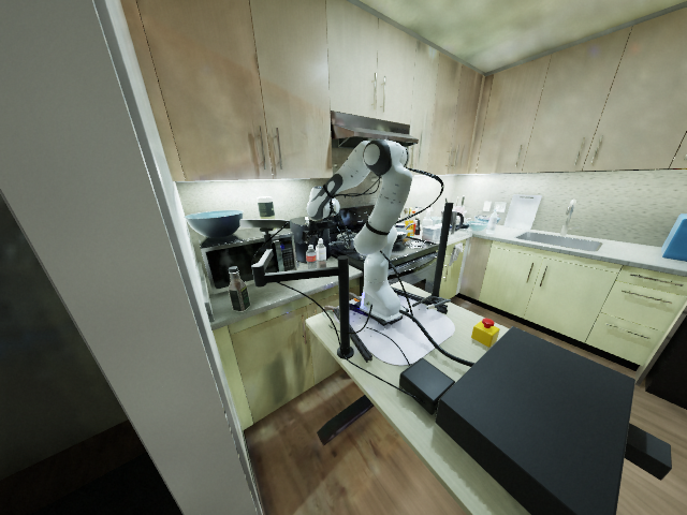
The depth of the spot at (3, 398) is 103.3 centimeters.
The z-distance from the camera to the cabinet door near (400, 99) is 157.1 centimeters.
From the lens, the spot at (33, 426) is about 112.2 centimeters away.
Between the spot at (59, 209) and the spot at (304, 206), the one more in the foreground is the spot at (59, 209).
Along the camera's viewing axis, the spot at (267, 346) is 115.0 centimeters out.
